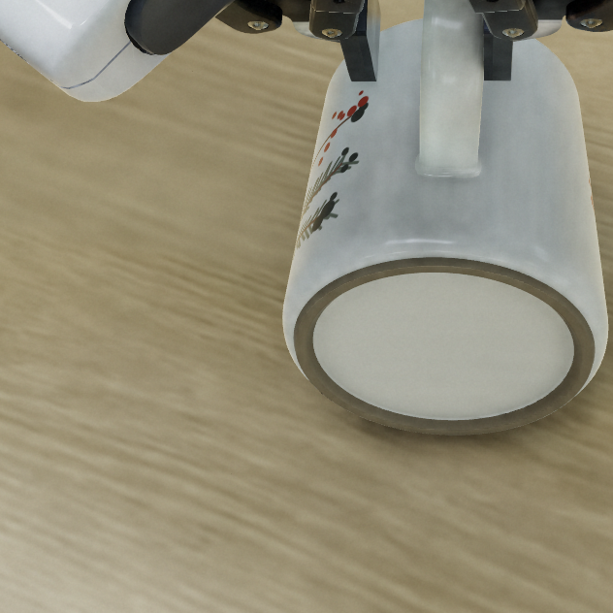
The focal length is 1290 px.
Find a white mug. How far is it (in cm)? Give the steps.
Position in the image: (416, 198)
Edges: (308, 178), (597, 236)
Size in the image = √((597 - 308)² + (236 - 178)²) = 295 px
Physical size ≈ 9.0 cm
Distance from the camera = focal length · physical size / size in the image = 1290 · 9.0 / 295 = 39.4 cm
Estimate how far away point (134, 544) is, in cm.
42.1
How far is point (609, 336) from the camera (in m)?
0.441
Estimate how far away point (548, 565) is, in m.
0.396
